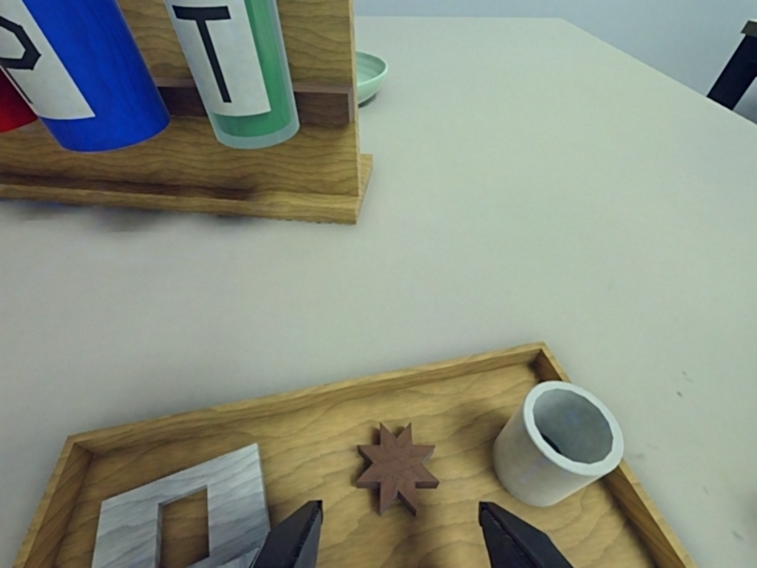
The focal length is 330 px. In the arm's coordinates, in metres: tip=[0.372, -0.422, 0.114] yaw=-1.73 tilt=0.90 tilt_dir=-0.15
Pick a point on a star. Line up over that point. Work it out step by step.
Star: at (400, 478)
Spot straight below the gripper: (396, 523)
Error right in the image ≈ 0.001 m
Error up in the image ≈ 0.010 m
Image right, in the arm's axes = (cos(yaw), sin(yaw)) = (cos(-1.73), sin(-1.73)) = (-0.159, -0.987)
Image up, in the arm's axes = (-sin(yaw), cos(yaw)) = (0.987, -0.159)
Move = error right * image right + error up * image up = 0.001 * (-0.159, -0.987) + 0.010 * (0.987, -0.159) = (0.010, -0.003) m
Goal = tip + move = (0.372, -0.422) + (0.010, -0.003) = (0.382, -0.425) m
Length of the move = sqrt(0.010^2 + (-0.003)^2) = 0.010 m
Lined up before moving (within 0.02 m)? 0.010 < 0.02, so yes
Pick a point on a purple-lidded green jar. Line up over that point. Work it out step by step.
Purple-lidded green jar: at (237, 86)
Spot straight below the gripper: (396, 523)
Error right in the image ≈ -0.058 m
Error up in the image ≈ 0.122 m
Image right, in the arm's axes = (cos(yaw), sin(yaw)) = (cos(-1.73), sin(-1.73)) = (-0.159, -0.987)
Image up, in the arm's axes = (-sin(yaw), cos(yaw)) = (0.987, -0.159)
Move = error right * image right + error up * image up = -0.058 * (-0.159, -0.987) + 0.122 * (0.987, -0.159) = (0.130, 0.038) m
Goal = tip + move = (0.372, -0.422) + (0.130, 0.038) = (0.502, -0.384) m
Length of the move = sqrt(0.130^2 + 0.038^2) = 0.135 m
Lined up before moving (within 0.02 m)? 0.135 >= 0.02, so no
